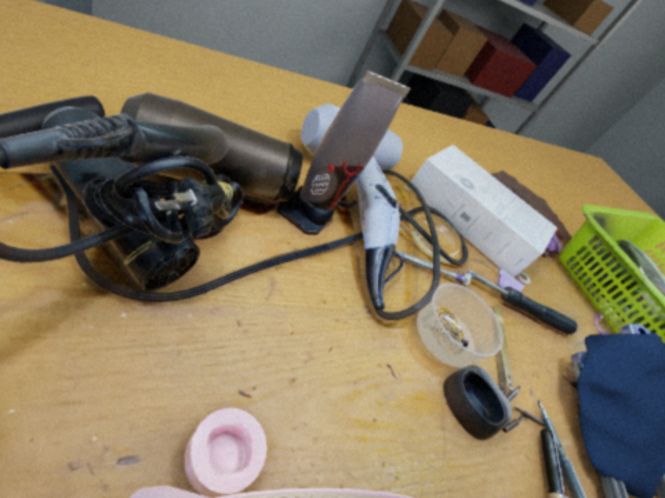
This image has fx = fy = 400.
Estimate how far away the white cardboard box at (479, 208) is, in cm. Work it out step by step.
Actual size ≈ 16.4 cm
Endpoints: (423, 163), (539, 256)
Apparent size = √((539 − 423)² + (256 − 163)²) = 149 px
Depth = focal length × actual size / apparent size = 400 × 16.4 / 149 = 44.0 cm
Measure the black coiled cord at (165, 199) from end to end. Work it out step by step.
Actual size ≈ 11.9 cm
Endpoints: (82, 199), (242, 199)
Apparent size = 242 − 82 = 160 px
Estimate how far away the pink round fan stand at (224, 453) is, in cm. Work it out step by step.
Actual size ≈ 4.4 cm
Endpoints: (184, 453), (266, 453)
Apparent size = 266 − 184 = 82 px
Depth = focal length × actual size / apparent size = 400 × 4.4 / 82 = 21.5 cm
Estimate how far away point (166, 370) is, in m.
0.25
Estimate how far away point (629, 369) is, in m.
0.34
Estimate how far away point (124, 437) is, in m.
0.22
